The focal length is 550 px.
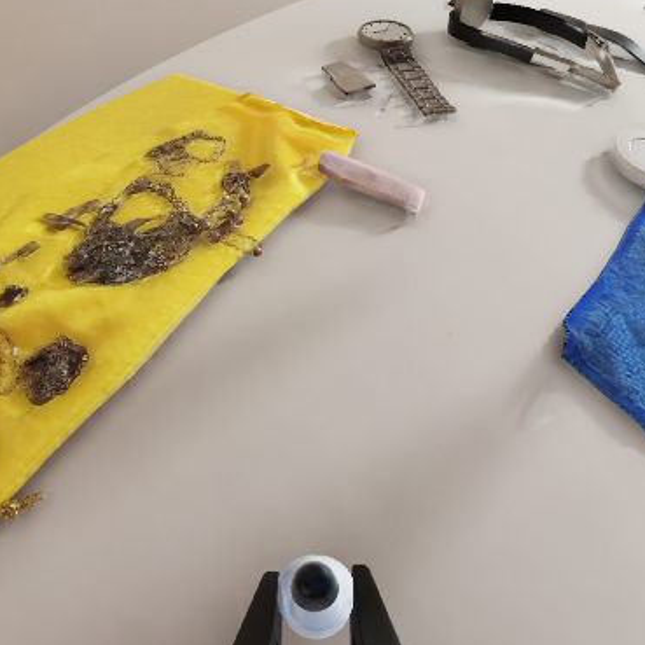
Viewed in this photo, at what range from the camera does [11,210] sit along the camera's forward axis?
10.50 inches

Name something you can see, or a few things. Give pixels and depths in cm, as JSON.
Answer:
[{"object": "steel wristwatch", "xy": [401, 56], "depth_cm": 32.9}, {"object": "round lid", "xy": [640, 161], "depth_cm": 25.6}]

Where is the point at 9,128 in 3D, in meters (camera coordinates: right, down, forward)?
(-0.226, -0.150, 0.347)

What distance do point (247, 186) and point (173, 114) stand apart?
0.089m

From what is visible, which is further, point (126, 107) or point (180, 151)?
point (126, 107)

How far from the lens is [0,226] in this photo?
0.260 meters

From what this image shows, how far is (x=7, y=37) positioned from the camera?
11.92 inches

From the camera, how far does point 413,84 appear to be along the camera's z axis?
30.9 cm

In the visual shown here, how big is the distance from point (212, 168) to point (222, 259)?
6.3 centimetres

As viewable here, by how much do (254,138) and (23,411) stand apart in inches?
6.90

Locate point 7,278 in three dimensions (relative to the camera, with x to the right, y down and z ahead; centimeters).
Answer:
(-15.1, -2.5, 23.8)

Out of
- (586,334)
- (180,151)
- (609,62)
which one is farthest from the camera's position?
(609,62)

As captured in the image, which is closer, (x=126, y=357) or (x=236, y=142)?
(x=126, y=357)

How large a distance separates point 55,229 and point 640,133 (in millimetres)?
321

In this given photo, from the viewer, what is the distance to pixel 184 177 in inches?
10.48

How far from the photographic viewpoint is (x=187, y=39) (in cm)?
41.2

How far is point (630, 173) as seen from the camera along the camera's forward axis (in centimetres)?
26.0

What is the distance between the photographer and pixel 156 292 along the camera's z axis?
0.225 m
